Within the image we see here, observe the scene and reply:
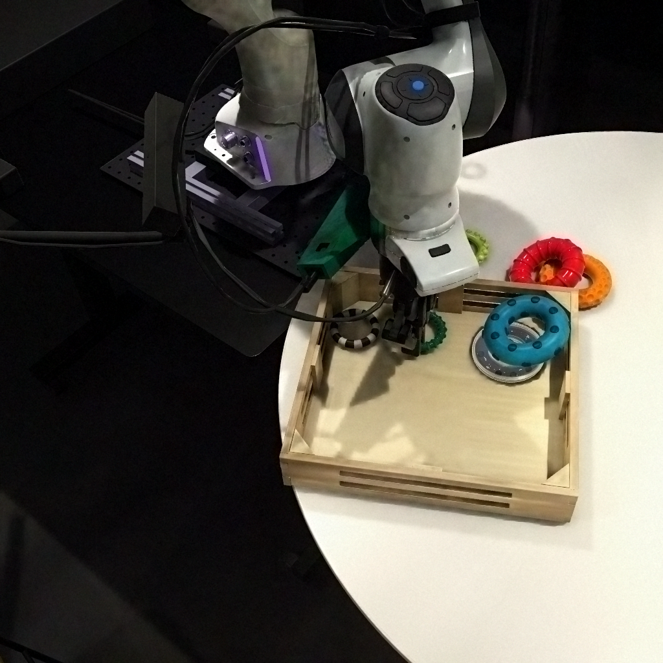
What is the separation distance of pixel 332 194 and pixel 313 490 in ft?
1.98

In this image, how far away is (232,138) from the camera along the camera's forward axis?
4.362 ft

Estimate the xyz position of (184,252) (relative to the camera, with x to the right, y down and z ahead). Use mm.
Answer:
(-228, -123, 1336)

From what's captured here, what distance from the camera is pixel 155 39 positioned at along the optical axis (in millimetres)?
1768

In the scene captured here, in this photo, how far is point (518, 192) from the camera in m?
1.21

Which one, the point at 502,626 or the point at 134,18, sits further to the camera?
the point at 134,18

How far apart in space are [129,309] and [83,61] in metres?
0.91

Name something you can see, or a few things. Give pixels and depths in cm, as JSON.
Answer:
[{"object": "red ring", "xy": [575, 274], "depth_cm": 102.9}, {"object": "blue ring", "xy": [509, 356], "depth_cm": 95.8}]

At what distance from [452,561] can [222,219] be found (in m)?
0.71

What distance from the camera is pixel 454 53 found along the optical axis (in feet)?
2.74

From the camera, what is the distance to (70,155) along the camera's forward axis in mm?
1528

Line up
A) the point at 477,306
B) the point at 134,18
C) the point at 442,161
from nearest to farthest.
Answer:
the point at 442,161
the point at 477,306
the point at 134,18

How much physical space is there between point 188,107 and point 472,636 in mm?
548

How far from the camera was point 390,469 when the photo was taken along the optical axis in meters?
0.87

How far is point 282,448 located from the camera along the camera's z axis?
889 mm

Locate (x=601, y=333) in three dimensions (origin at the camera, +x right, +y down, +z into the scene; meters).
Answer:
(0.325, 0.003, 1.034)

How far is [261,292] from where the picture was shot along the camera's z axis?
4.147ft

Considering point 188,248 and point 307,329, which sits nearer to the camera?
point 307,329
